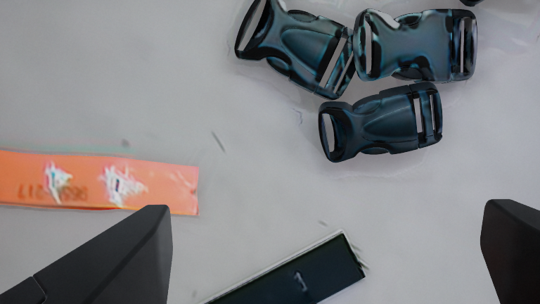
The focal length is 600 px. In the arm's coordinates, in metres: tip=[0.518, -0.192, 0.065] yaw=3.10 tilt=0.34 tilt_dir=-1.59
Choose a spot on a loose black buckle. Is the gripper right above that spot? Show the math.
Loose black buckle: pixel (288, 51)
Going straight down, the gripper lands at: (294, 173)
Gap right in the picture ≈ -0.002 m
Gap up in the picture ≈ 0.047 m
Picture right, in the arm's axes = (cos(yaw), sin(yaw)) = (cos(3.10), sin(3.10)) = (-0.999, 0.042)
Picture up, in the arm's axes = (-sin(yaw), cos(yaw)) = (-0.042, -0.999)
Move = gap right · picture right + gap up · picture up = -0.002 · (-0.999, 0.042) + 0.047 · (-0.042, -0.999) = (0.000, -0.047) m
New position = tip + move = (0.518, -0.192) + (0.000, -0.047) = (0.518, -0.239) m
Distance to move = √(0.000² + (-0.047)²) = 0.047 m
Lined up (within 0.02 m)? 0.047 ≥ 0.02, so no
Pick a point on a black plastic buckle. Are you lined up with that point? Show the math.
Black plastic buckle: pixel (357, 129)
Going straight down, the gripper lands at: (294, 173)
Gap right in the picture ≈ 0.023 m
Gap up in the picture ≈ 0.017 m
Picture right, in the arm's axes = (cos(yaw), sin(yaw)) = (cos(3.10), sin(3.10)) = (-0.999, 0.042)
Picture up, in the arm's axes = (-sin(yaw), cos(yaw)) = (-0.042, -0.999)
Move = gap right · picture right + gap up · picture up = 0.023 · (-0.999, 0.042) + 0.017 · (-0.042, -0.999) = (-0.024, -0.016) m
New position = tip + move = (0.518, -0.192) + (-0.024, -0.016) = (0.494, -0.208) m
Distance to move = √((-0.024)² + (-0.016)²) = 0.029 m
Lined up (within 0.02 m)? 0.029 ≥ 0.02, so no
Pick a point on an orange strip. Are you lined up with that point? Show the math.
Orange strip: pixel (100, 184)
Going straight down, the gripper lands at: (294, 173)
Gap right in the picture ≈ -0.076 m
Gap up in the picture ≈ -0.003 m
Picture right, in the arm's axes = (cos(yaw), sin(yaw)) = (cos(3.10), sin(3.10)) = (-0.999, 0.042)
Picture up, in the arm's axes = (-sin(yaw), cos(yaw)) = (-0.042, -0.999)
Move = gap right · picture right + gap up · picture up = -0.076 · (-0.999, 0.042) + (-0.003) · (-0.042, -0.999) = (0.076, 0.000) m
New position = tip + move = (0.518, -0.192) + (0.076, 0.000) = (0.594, -0.192) m
Distance to move = √(0.076² + 0.000²) = 0.076 m
Lined up (within 0.02 m)? 0.076 ≥ 0.02, so no
